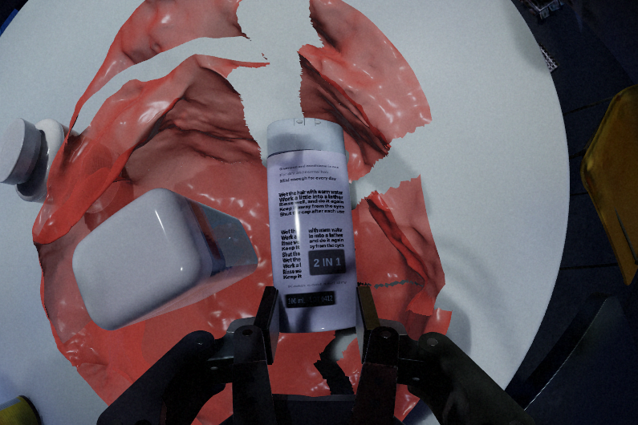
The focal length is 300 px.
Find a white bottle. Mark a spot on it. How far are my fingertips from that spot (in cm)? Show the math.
Where the fingertips would meet: at (318, 301), depth ≈ 16.0 cm
White bottle: at (292, 183), depth ≈ 15.4 cm
Forward = object depth - fingertip depth = 15.4 - 16.0 = -0.6 cm
Right of the fingertips ≈ -1.3 cm
Down from the fingertips ≈ -6.3 cm
Total distance = √(forward² + right² + down²) = √((-0.6)² + (-1.3)² + (-6.3)²) = 6.5 cm
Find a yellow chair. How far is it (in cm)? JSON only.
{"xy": [626, 192], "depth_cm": 52.7}
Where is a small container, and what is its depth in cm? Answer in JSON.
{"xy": [171, 271], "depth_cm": 9.0}
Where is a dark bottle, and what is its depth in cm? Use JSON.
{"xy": [26, 410], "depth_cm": 17.6}
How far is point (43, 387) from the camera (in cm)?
19.1
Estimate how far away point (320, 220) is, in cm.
15.2
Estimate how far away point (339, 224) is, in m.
0.156
